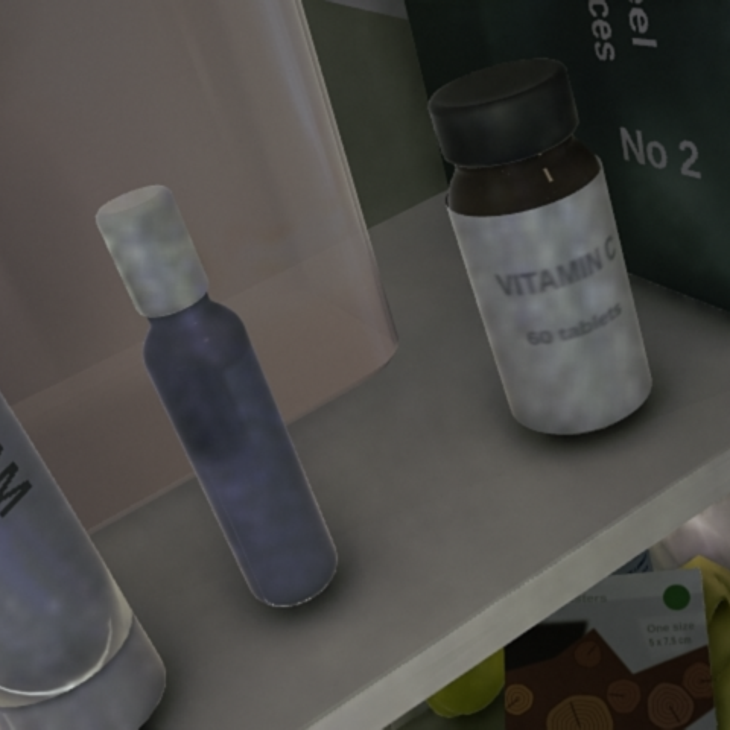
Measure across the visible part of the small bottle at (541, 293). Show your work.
Actual size ≈ 4.5 cm
Edge pixels: (479, 311), (626, 270)
Size in pixels = √((626 - 479)² + (311 - 270)²) = 153 px
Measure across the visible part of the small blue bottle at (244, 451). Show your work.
Actual size ≈ 2.7 cm
Edge pixels: (194, 472), (288, 433)
Size in pixels = √((288 - 194)² + (472 - 433)²) = 102 px
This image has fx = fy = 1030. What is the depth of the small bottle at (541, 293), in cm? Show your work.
Depth = focal length × actual size / size in pixels = 1030 × 4.5 / 153 = 30.3 cm
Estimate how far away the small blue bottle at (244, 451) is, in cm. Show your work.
Depth = focal length × actual size / size in pixels = 1030 × 2.7 / 102 = 27.3 cm
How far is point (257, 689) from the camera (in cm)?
27.1
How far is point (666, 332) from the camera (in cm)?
36.4
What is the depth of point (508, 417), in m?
0.347
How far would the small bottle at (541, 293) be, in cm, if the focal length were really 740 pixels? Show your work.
Depth = focal length × actual size / size in pixels = 740 × 4.5 / 153 = 21.8 cm
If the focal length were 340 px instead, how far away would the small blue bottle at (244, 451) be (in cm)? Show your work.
Depth = focal length × actual size / size in pixels = 340 × 2.7 / 102 = 9.0 cm
